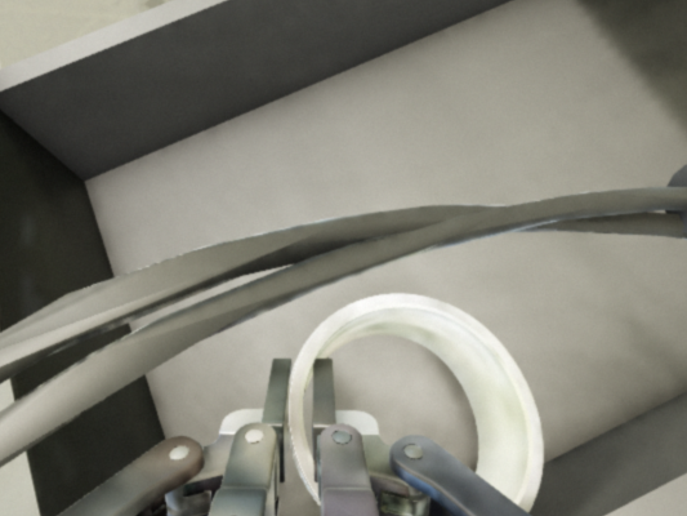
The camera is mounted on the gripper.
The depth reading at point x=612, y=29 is 31.1 cm.
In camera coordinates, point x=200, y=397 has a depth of 24.6 cm.
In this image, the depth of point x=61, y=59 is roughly 20.8 cm.
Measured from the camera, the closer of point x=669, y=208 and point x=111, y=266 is point x=669, y=208.
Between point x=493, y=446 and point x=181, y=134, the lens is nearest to point x=493, y=446.
